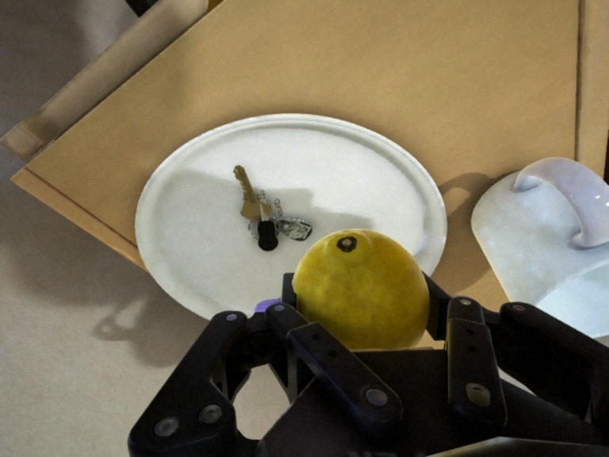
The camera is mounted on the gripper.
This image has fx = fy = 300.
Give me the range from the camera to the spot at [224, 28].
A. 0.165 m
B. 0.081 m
A.
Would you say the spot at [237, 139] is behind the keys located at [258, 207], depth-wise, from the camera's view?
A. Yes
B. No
B.
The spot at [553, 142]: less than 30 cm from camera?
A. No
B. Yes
B.
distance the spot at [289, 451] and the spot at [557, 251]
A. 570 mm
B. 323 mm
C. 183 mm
C.
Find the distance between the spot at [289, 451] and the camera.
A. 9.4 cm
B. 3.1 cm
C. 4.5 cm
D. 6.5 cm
D.
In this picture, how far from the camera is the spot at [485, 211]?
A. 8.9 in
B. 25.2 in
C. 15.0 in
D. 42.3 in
A.
